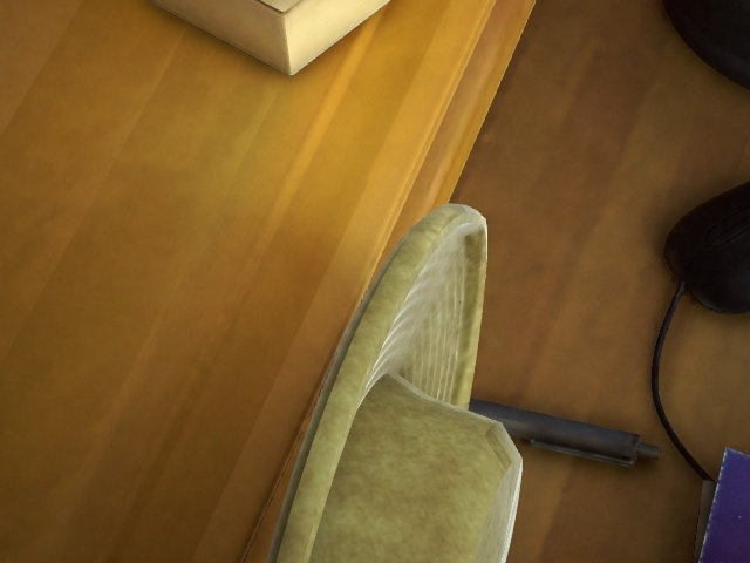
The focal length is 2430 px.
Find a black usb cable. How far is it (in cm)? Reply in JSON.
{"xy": [677, 443], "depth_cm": 103.7}
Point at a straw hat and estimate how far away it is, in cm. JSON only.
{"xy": [393, 439], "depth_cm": 47.5}
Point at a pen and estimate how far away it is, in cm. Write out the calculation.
Position in the image: (571, 433)
Opposite edges: (559, 451), (566, 418)
Apparent span = sqrt((566 - 559)**2 + (451 - 418)**2) = 34 px
Real span ~ 1.4 cm
Distance = focal length * real span / apparent span = 2430 * 1.4 / 34 = 100.1 cm
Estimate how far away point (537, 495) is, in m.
1.025
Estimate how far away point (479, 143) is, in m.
1.155
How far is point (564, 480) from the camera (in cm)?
103.0
